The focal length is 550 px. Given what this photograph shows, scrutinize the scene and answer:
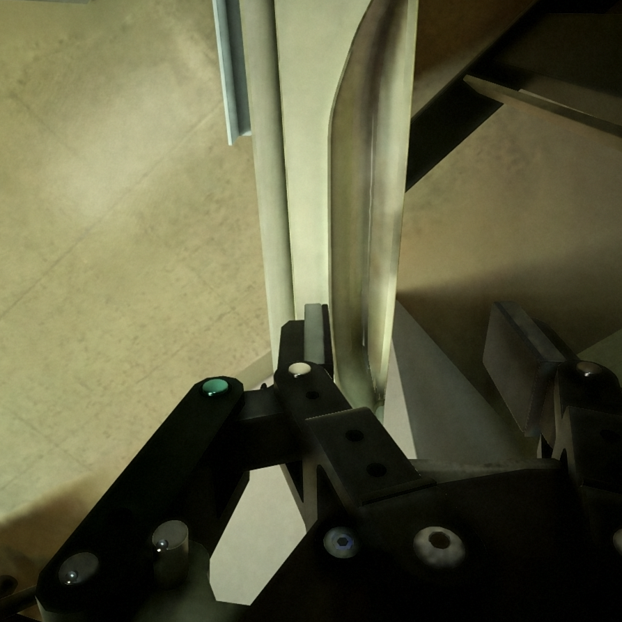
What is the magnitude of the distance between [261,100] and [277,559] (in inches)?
27.56

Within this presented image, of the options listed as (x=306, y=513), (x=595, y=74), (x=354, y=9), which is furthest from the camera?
(x=595, y=74)

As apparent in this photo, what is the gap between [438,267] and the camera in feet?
3.53

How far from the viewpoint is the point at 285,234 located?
0.18 m

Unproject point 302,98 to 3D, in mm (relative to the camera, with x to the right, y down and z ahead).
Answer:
(-2, -58, 149)

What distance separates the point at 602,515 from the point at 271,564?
736 mm

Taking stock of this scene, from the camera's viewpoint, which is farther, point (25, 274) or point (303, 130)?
point (25, 274)

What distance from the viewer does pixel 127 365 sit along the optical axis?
1.20m

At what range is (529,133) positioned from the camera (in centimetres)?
95.2

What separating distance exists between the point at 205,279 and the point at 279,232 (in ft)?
3.10

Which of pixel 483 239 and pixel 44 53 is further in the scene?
pixel 483 239

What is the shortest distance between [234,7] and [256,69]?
0.41 m

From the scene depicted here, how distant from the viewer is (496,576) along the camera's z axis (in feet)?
0.25

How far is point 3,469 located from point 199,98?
106.1 centimetres

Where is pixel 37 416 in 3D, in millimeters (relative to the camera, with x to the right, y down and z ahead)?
(-652, 250, 1279)

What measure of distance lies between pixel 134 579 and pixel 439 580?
0.142ft

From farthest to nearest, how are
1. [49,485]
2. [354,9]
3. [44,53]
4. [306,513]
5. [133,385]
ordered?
[49,485], [133,385], [44,53], [354,9], [306,513]

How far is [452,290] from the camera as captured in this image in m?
1.10

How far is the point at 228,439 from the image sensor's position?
115mm

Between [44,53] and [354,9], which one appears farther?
[44,53]

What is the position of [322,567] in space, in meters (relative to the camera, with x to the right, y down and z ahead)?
(0.002, 0.037, 0.078)

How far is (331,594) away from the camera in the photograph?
0.07 m

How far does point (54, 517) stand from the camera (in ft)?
4.74
